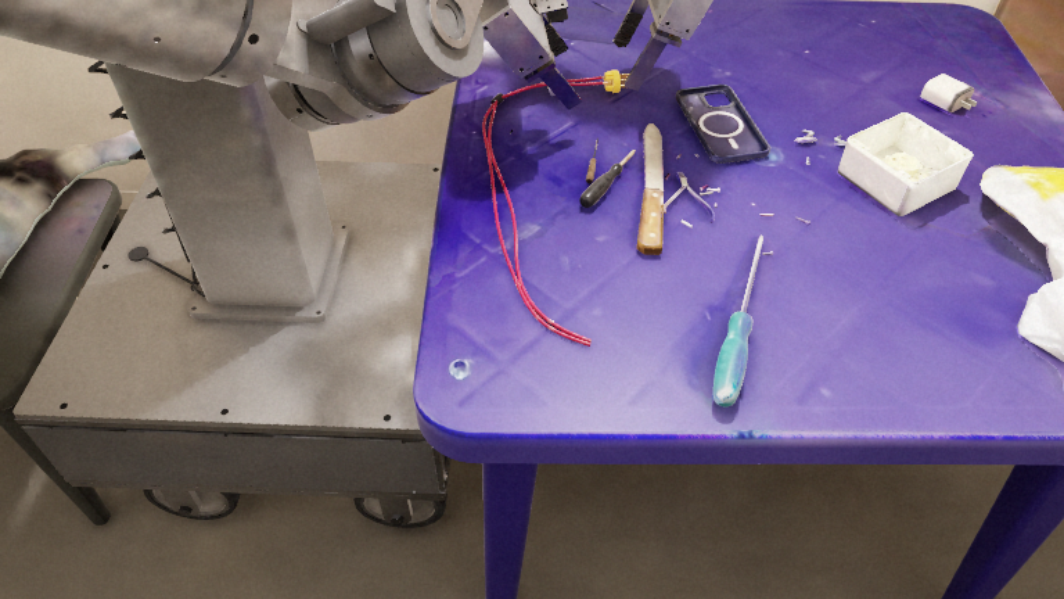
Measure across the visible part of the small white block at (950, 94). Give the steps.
Actual span ≈ 6.8 cm
Edges: (926, 82), (975, 106)
Apparent span = √((975 − 926)² + (106 − 82)²) = 55 px
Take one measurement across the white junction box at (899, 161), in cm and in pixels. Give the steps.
Actual span ≈ 12.6 cm
Edges: (855, 134), (948, 192)
Apparent span = √((948 − 855)² + (192 − 134)²) = 110 px
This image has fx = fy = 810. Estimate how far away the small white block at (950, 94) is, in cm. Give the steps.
Depth = focal length × actual span ÷ apparent span = 810 × 6.8 ÷ 55 = 100.1 cm
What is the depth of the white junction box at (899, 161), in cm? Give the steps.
Depth = focal length × actual span ÷ apparent span = 810 × 12.6 ÷ 110 = 92.8 cm
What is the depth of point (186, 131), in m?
0.892
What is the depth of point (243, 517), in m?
1.358
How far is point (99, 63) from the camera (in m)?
0.902
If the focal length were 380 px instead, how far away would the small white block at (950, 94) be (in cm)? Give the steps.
Depth = focal length × actual span ÷ apparent span = 380 × 6.8 ÷ 55 = 47.0 cm
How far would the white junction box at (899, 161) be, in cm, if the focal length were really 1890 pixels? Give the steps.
Depth = focal length × actual span ÷ apparent span = 1890 × 12.6 ÷ 110 = 216.5 cm
